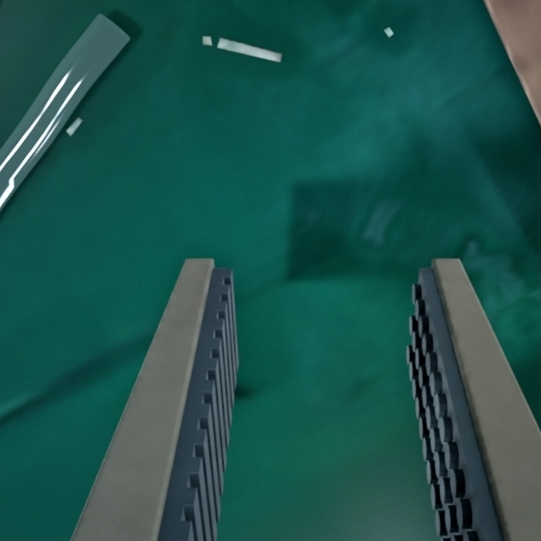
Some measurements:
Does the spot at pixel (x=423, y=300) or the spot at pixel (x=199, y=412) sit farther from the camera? the spot at pixel (x=423, y=300)
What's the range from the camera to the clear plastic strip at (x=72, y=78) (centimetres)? roughly 11.9 cm
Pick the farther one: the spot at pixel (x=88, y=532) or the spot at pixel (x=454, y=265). the spot at pixel (x=454, y=265)
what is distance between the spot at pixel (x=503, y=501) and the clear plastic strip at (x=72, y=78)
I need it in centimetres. roughly 9.0 cm
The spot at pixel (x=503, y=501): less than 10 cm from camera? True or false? true
